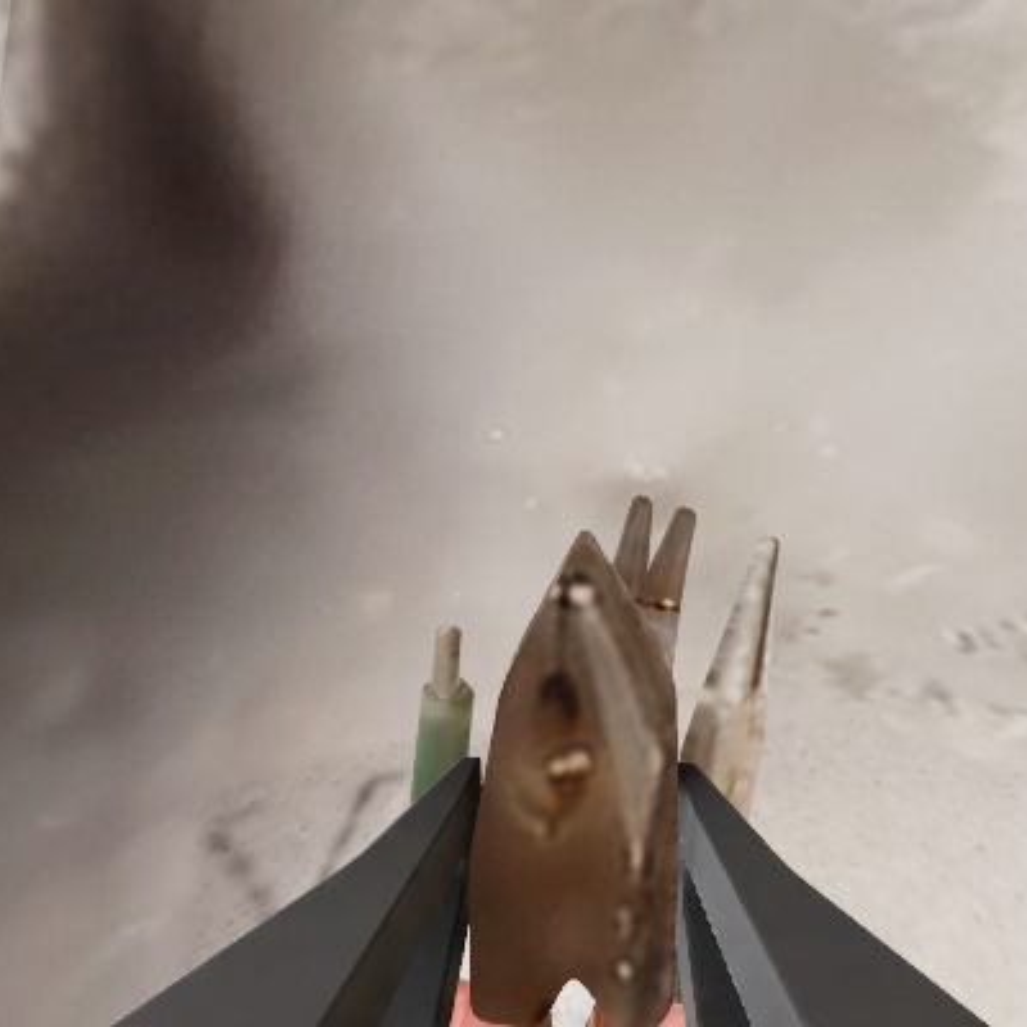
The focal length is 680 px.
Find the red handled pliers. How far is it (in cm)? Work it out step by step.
Pixel: (604, 920)
Edge pixels: (483, 779), (677, 779)
Apparent size = 677 - 483 = 194 px
Actual size ≈ 2.7 cm
Distance = focal length * actual size / apparent size = 680 * 2.7 / 194 = 9.5 cm
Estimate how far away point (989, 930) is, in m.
0.133
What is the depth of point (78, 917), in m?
0.115
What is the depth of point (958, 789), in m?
0.134
